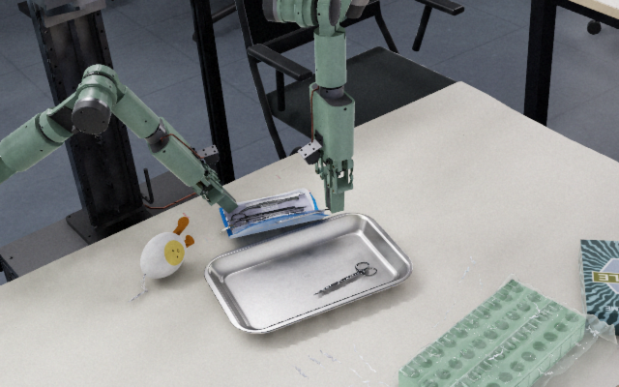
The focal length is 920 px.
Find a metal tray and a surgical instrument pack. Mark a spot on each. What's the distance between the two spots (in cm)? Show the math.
Metal tray: at (278, 278), depth ≈ 149.0 cm
Surgical instrument pack: at (309, 205), depth ≈ 165.0 cm
Offset across the image ≈ 12.7 cm
Depth offset = 165.0 − 149.0 = 16.0 cm
Distance = √(offset across the image² + depth offset²) = √(12.7² + 16.0²) = 20.4 cm
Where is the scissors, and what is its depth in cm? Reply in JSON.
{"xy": [344, 280], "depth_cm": 146.5}
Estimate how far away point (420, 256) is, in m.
1.511
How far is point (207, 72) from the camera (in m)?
2.615
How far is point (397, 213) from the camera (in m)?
1.615
